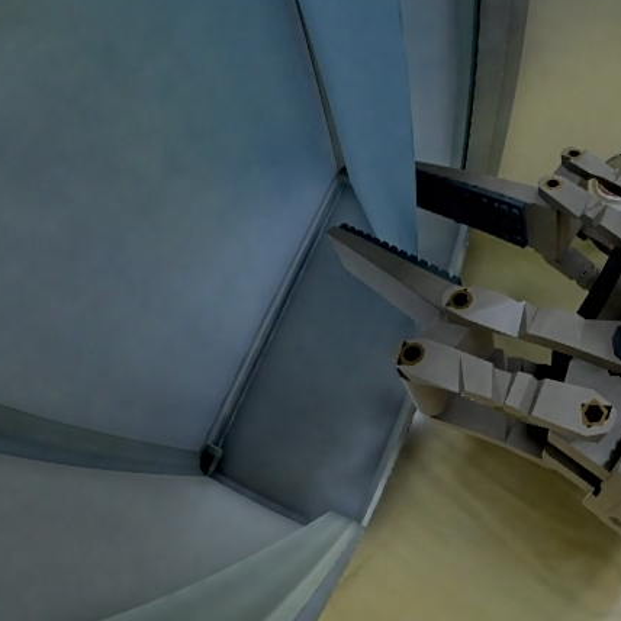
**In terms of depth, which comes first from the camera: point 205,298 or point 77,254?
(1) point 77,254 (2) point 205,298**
1

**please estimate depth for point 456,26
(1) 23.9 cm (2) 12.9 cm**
2

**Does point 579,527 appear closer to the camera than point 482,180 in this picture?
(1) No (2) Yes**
1

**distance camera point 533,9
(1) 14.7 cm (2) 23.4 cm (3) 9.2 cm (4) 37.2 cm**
3

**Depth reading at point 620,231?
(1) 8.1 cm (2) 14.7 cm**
1

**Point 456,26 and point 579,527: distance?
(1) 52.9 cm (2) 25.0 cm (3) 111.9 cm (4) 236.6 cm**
2

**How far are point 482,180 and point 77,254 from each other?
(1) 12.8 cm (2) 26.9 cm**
1

